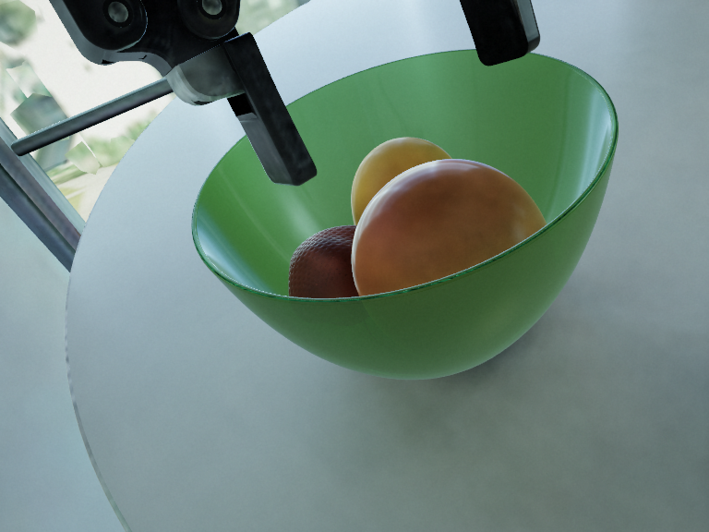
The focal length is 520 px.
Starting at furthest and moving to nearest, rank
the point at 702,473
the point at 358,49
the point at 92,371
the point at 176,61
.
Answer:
the point at 358,49
the point at 92,371
the point at 702,473
the point at 176,61

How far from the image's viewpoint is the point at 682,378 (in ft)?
0.605

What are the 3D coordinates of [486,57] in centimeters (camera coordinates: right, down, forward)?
(4.4, -6.9, 17.2)

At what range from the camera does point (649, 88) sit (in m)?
0.320

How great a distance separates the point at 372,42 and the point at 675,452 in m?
0.459

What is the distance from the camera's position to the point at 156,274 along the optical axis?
332 millimetres

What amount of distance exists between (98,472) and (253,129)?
18.1 cm

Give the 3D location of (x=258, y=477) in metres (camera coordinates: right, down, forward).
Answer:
(-0.038, 0.083, 0.206)

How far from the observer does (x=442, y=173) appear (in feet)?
0.553

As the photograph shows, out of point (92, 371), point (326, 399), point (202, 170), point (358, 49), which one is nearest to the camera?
point (326, 399)

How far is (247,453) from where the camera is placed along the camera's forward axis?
215 millimetres

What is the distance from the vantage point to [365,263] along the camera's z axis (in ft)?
0.573

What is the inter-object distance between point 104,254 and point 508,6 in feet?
1.040

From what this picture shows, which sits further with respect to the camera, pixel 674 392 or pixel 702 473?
pixel 674 392

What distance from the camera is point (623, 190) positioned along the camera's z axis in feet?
0.858

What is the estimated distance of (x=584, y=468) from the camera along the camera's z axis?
0.172m

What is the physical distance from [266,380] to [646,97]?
10.83 inches

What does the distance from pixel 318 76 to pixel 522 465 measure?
413 mm

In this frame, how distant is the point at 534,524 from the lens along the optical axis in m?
0.165

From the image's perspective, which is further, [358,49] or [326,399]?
[358,49]

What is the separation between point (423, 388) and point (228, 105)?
0.392 meters

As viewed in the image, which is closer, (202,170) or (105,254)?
(105,254)

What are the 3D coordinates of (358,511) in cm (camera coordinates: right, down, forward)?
(0.1, 8.7, 18.4)
